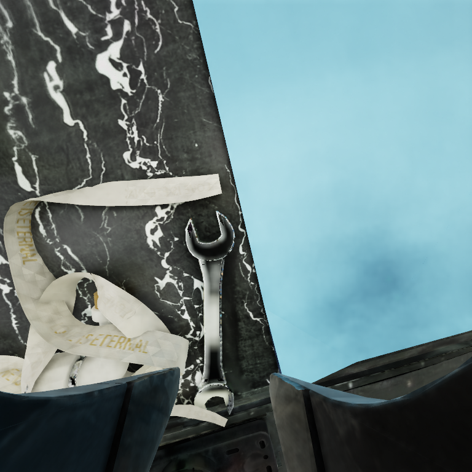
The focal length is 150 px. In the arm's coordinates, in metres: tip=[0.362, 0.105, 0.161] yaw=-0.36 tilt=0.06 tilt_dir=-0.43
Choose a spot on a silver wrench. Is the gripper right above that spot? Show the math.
Silver wrench: at (211, 268)
Spot straight below the gripper: (225, 295)
Gap right in the image ≈ -0.013 m
Gap up in the image ≈ 0.032 m
Image right, in the arm's axes = (cos(yaw), sin(yaw)) = (cos(-0.36), sin(-0.36)) = (0.936, -0.352)
Image up, in the arm's axes = (-sin(yaw), cos(yaw)) = (0.352, 0.936)
Move = gap right × image right + gap up × image up = -0.013 × (0.936, -0.352) + 0.032 × (0.352, 0.936) = (-0.001, 0.035) m
Target = tip + move = (0.362, 0.105) + (-0.001, 0.035) = (0.361, 0.140) m
Distance to move = √((-0.001)² + 0.035²) = 0.035 m
Lined up (within 0.02 m)? 0.035 ≥ 0.02, so no
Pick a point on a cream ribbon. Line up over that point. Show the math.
Cream ribbon: at (54, 319)
Spot straight below the gripper: (225, 295)
Gap right in the image ≈ -0.149 m
Gap up in the image ≈ -0.005 m
Image right, in the arm's axes = (cos(yaw), sin(yaw)) = (cos(-0.36), sin(-0.36)) = (0.936, -0.352)
Image up, in the arm's axes = (-sin(yaw), cos(yaw)) = (0.352, 0.936)
Move = gap right × image right + gap up × image up = -0.149 × (0.936, -0.352) + (-0.005) × (0.352, 0.936) = (-0.141, 0.048) m
Target = tip + move = (0.362, 0.105) + (-0.141, 0.048) = (0.221, 0.153) m
Distance to move = √((-0.141)² + 0.048²) = 0.149 m
Lined up already (within 0.02 m)? 0.149 ≥ 0.02, so no
